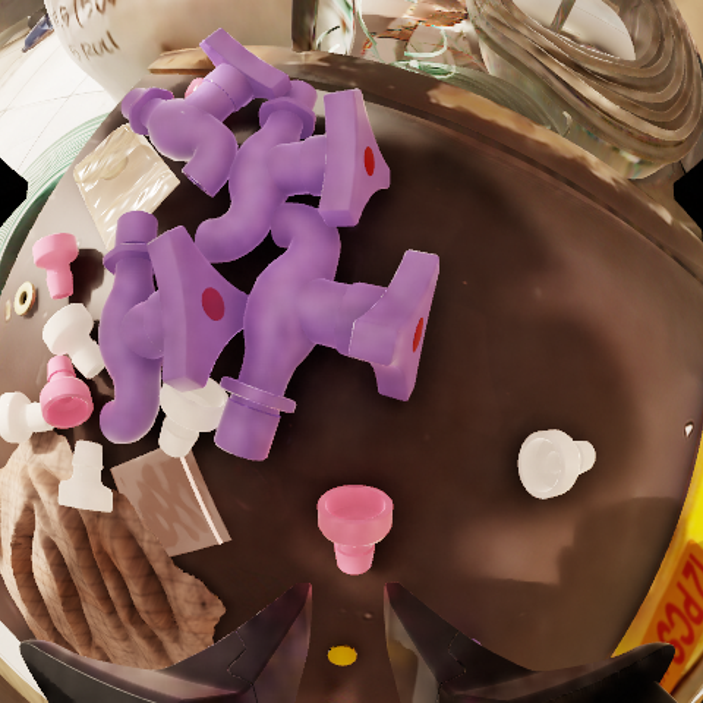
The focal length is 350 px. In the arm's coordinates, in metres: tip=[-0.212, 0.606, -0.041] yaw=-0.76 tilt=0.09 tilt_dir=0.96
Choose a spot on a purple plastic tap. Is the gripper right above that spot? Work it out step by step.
Purple plastic tap: pixel (214, 100)
Going straight down, the gripper lands at: (349, 572)
Gap right in the image ≈ -0.056 m
Gap up in the image ≈ 0.182 m
Image right, in the arm's axes = (cos(yaw), sin(yaw)) = (cos(-0.76), sin(-0.76)) = (0.725, -0.689)
Image up, in the arm's axes = (-sin(yaw), cos(yaw)) = (0.689, 0.725)
Move = gap right · image right + gap up · image up = -0.056 · (0.725, -0.689) + 0.182 · (0.689, 0.725) = (0.085, 0.171) m
New position = tip + move = (-0.212, 0.606) + (0.085, 0.171) = (-0.127, 0.777) m
Length of the move = √(0.085² + 0.171²) = 0.191 m
Lined up (within 0.02 m)? 0.191 ≥ 0.02, so no
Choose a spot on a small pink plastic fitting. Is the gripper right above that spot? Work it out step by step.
Small pink plastic fitting: pixel (350, 533)
Going straight down, the gripper lands at: (349, 572)
Gap right in the image ≈ 0.001 m
Gap up in the image ≈ 0.020 m
Image right, in the arm's axes = (cos(yaw), sin(yaw)) = (cos(-0.76), sin(-0.76)) = (0.725, -0.689)
Image up, in the arm's axes = (-sin(yaw), cos(yaw)) = (0.689, 0.725)
Move = gap right · image right + gap up · image up = 0.001 · (0.725, -0.689) + 0.020 · (0.689, 0.725) = (0.015, 0.014) m
New position = tip + move = (-0.212, 0.606) + (0.015, 0.014) = (-0.197, 0.620) m
Length of the move = √(0.015² + 0.014²) = 0.021 m
Lined up (within 0.02 m)? 0.021 ≥ 0.02, so no
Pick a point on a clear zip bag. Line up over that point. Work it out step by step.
Clear zip bag: pixel (151, 481)
Going straight down, the gripper lands at: (349, 572)
Gap right in the image ≈ -0.080 m
Gap up in the image ≈ 0.026 m
Image right, in the arm's axes = (cos(yaw), sin(yaw)) = (cos(-0.76), sin(-0.76)) = (0.725, -0.689)
Image up, in the arm's axes = (-sin(yaw), cos(yaw)) = (0.689, 0.725)
Move = gap right · image right + gap up · image up = -0.080 · (0.725, -0.689) + 0.026 · (0.689, 0.725) = (-0.040, 0.074) m
New position = tip + move = (-0.212, 0.606) + (-0.040, 0.074) = (-0.252, 0.680) m
Length of the move = √((-0.040)² + 0.074²) = 0.084 m
Lined up before moving (within 0.02 m)? 0.084 ≥ 0.02, so no
